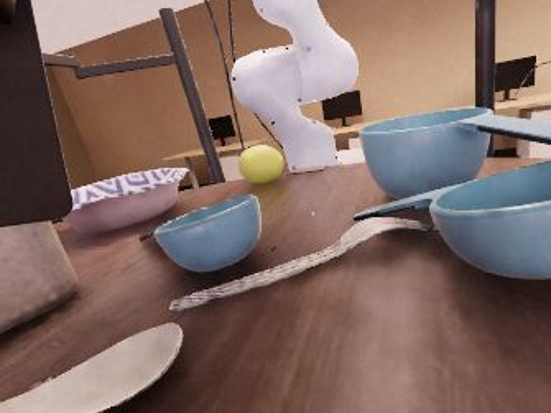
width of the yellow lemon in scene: 0.055 m.
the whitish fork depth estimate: 0.164 m.
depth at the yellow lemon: 0.378 m.
